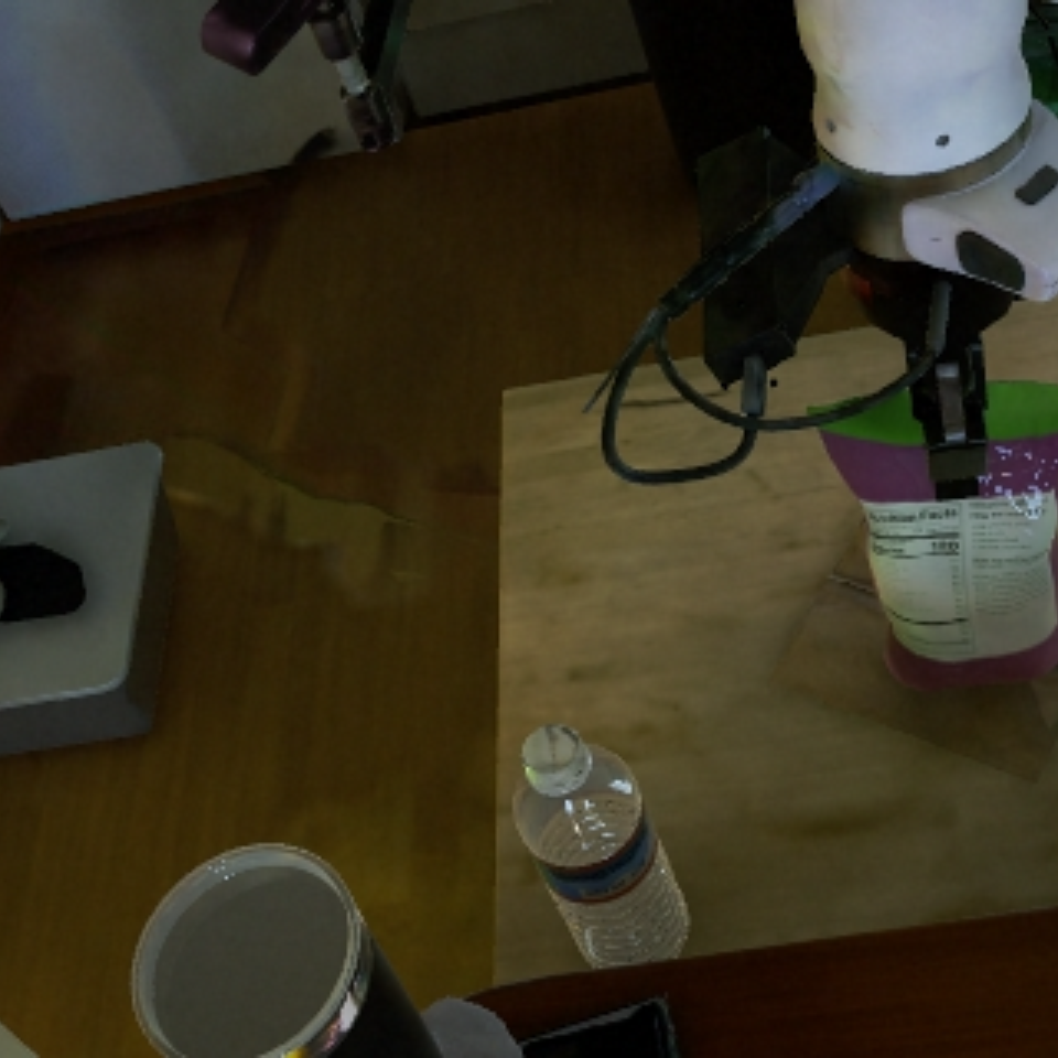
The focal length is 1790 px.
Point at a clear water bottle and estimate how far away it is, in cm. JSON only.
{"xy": [580, 861], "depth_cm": 85.5}
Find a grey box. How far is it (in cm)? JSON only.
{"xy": [47, 725], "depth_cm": 226.7}
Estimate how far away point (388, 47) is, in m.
1.10
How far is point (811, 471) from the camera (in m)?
1.16
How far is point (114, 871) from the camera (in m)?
2.19
